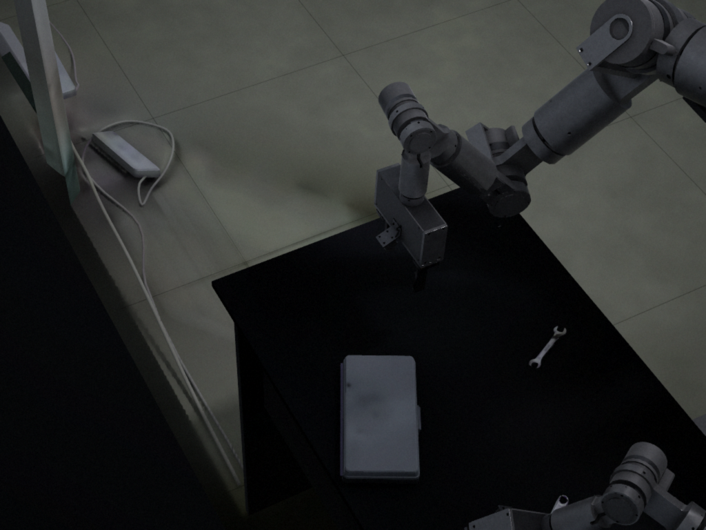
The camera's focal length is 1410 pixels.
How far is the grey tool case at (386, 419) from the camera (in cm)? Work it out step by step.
Actual span ~ 13.5 cm
Opposite edges: (340, 419), (420, 419)
Span in pixels = 420 - 340 = 80 px
Depth = focal length * actual span / span in pixels = 1410 * 13.5 / 80 = 237.9 cm
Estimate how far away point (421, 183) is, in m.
2.285
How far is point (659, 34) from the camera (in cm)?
218.1
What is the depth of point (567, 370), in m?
2.484
